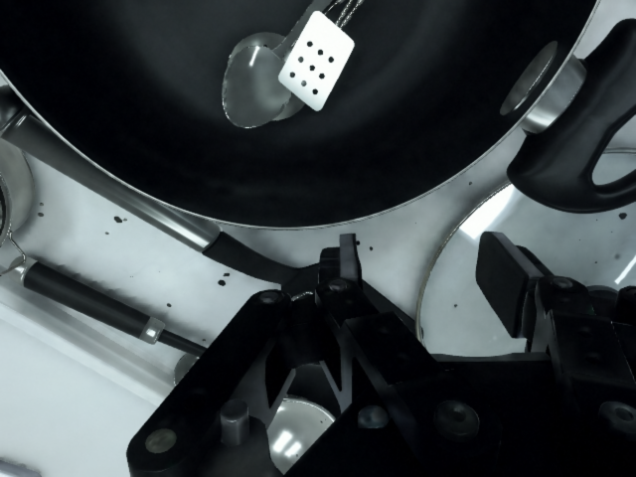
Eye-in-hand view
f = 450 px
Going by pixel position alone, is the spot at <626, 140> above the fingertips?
yes
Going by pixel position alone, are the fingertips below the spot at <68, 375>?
no
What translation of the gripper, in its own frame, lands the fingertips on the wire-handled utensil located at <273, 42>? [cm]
6.6 to the left, then 7.5 up, then 13.0 forward
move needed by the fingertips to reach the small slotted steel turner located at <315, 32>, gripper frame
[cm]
4.1 to the left, then 8.0 up, then 12.2 forward
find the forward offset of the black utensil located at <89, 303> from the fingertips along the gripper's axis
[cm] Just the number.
10.7
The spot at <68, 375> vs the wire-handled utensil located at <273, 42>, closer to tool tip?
wire-handled utensil located at <273, 42>
